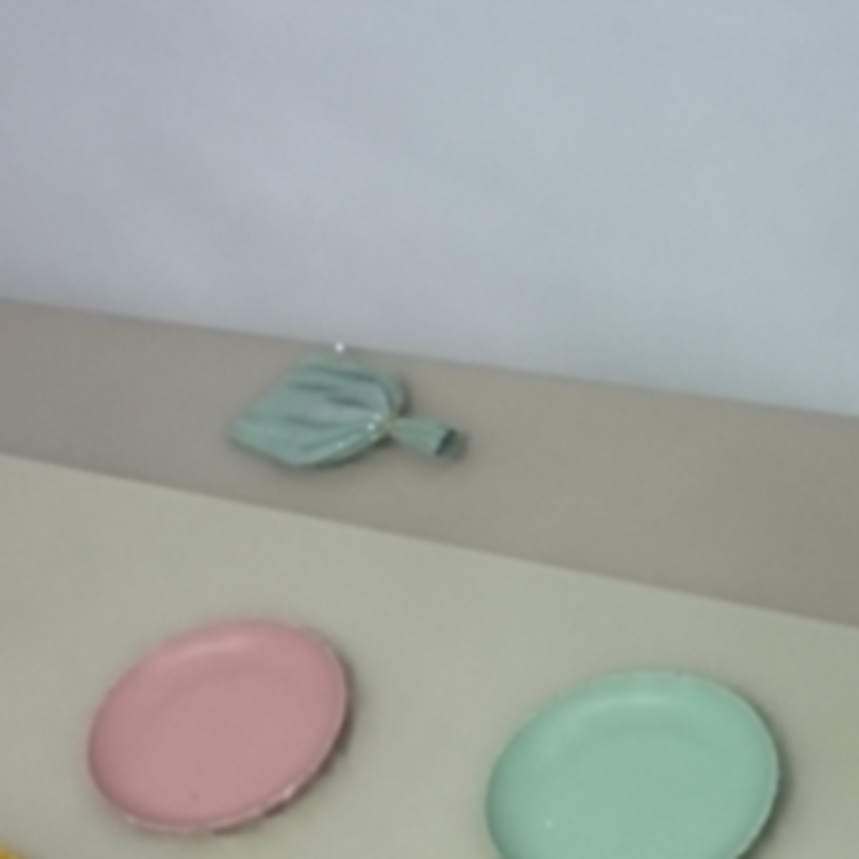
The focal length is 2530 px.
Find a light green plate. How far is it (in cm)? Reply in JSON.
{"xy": [625, 794], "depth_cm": 161.9}
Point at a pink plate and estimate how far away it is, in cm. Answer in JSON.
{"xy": [189, 740], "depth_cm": 177.2}
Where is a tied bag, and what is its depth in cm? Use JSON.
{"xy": [330, 414], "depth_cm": 192.6}
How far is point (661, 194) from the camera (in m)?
1.74
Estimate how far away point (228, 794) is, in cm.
172.6
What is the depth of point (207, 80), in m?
1.88
